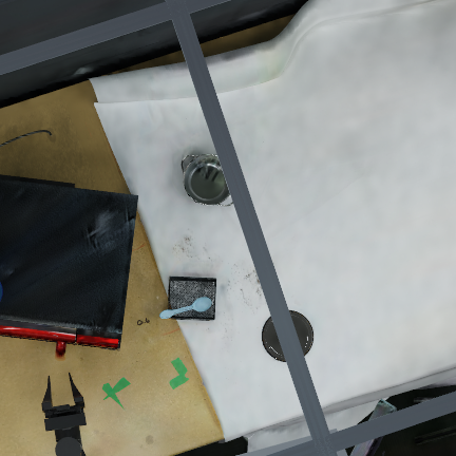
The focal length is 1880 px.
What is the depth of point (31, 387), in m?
4.427
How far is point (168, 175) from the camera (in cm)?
448.2
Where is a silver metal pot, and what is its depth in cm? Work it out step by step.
Position in the image: (197, 178)
Edge pixels: (195, 155), (212, 205)
Size in pixels = √((212 - 195)² + (205 - 155)²) = 53 px
Real size ≈ 12.8 cm
Distance from the camera = focal length · real size / size in pixels = 1880 · 12.8 / 53 = 454.0 cm
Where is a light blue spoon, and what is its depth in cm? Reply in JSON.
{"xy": [198, 306], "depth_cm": 443.4}
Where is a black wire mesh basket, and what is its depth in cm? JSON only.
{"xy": [201, 319], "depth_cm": 438.8}
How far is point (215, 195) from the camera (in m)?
4.477
